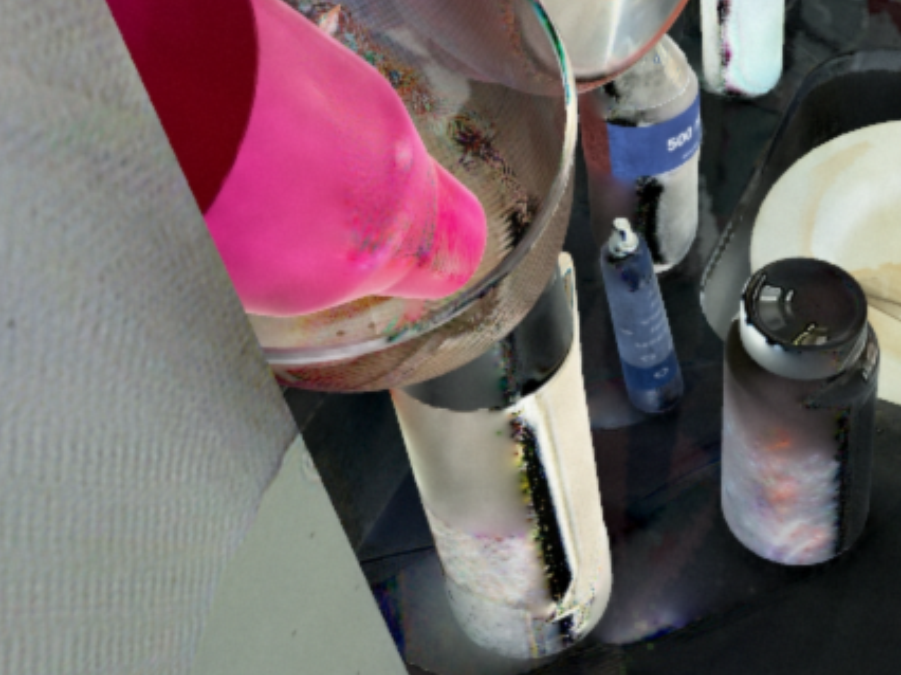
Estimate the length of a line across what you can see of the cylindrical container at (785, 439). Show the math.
Physical span ≈ 7.3 cm
Opposite edges: (723, 435), (873, 445)
Apparent span = √((873 - 723)² + (445 - 435)²) = 150 px
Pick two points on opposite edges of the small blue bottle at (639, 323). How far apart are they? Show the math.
Physical span ≈ 2.9 cm
Opposite edges: (615, 330), (666, 317)
Apparent span = √((666 - 615)² + (330 - 317)²) = 53 px
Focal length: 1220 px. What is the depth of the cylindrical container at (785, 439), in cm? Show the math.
Depth = focal length · physical span / apparent span = 1220 · 7.3 / 150 = 59.4 cm
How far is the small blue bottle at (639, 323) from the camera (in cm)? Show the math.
Depth = focal length · physical span / apparent span = 1220 · 2.9 / 53 = 66.8 cm
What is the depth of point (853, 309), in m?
0.55
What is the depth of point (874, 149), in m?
0.88
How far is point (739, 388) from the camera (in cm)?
56.2
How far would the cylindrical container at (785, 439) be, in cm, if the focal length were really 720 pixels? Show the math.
Depth = focal length · physical span / apparent span = 720 · 7.3 / 150 = 35.0 cm
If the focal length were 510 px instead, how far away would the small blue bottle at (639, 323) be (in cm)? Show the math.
Depth = focal length · physical span / apparent span = 510 · 2.9 / 53 = 27.9 cm
